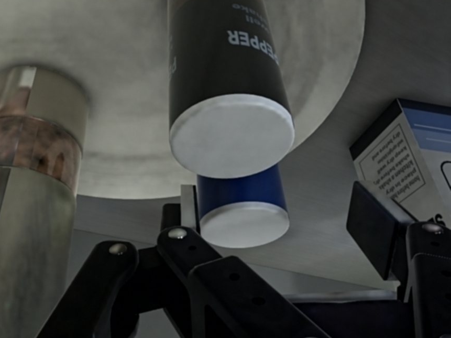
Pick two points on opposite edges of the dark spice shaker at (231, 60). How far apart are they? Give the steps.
Physical size ≈ 3.7 cm
Endpoints: (168, 61), (278, 60)
Size in the image = √((278 - 168)² + (61 - 60)²) = 110 px
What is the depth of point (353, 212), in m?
0.162
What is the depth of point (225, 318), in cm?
8.4
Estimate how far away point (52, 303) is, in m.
0.159
